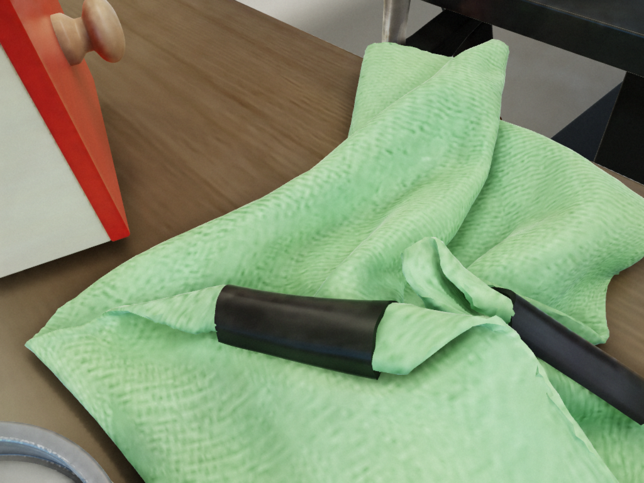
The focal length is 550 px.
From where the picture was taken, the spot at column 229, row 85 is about two hundred sixty-three millimetres away.
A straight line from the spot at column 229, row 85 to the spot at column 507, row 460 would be two hundred fourteen millimetres long.
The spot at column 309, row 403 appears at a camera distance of one hundred twenty-one millimetres.
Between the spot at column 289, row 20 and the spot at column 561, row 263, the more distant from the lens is the spot at column 289, row 20.
